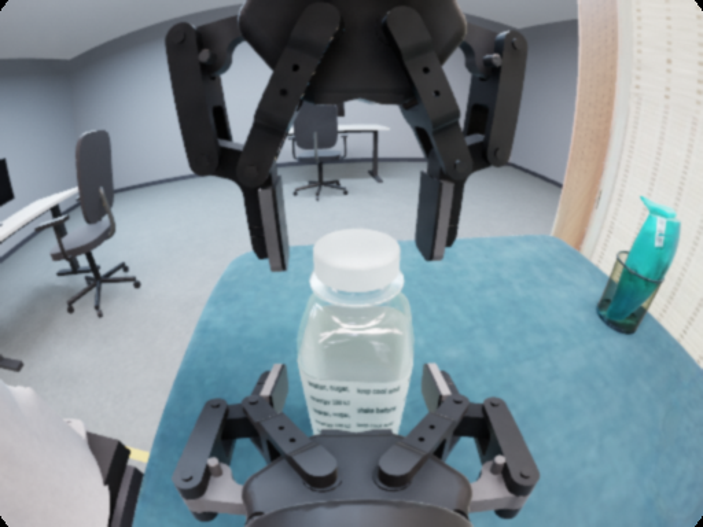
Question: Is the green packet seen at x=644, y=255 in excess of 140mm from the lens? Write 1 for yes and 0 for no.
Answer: 1

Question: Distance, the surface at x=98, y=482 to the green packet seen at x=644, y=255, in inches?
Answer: Around 24.6in, point to point.

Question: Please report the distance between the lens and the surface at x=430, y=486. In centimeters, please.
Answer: About 8.1cm.

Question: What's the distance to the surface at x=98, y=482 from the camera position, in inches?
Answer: That's 5.1in.

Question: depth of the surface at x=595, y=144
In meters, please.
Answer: I'd estimate 0.537m.

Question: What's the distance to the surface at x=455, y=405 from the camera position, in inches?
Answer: Roughly 5.0in.

